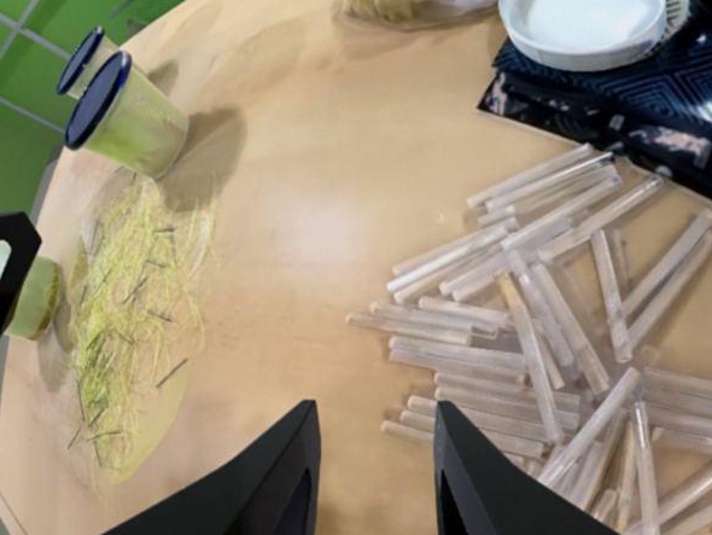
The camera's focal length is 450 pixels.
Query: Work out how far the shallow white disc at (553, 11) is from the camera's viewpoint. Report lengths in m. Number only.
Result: 0.223
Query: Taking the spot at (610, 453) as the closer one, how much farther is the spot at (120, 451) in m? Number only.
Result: 0.184
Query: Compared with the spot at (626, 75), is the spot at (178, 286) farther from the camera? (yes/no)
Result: yes
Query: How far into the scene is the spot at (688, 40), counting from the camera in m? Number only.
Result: 0.176
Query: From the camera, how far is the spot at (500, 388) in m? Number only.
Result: 0.185
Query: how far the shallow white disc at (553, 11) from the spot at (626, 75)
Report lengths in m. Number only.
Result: 0.065
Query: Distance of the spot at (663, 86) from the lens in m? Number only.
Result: 0.181
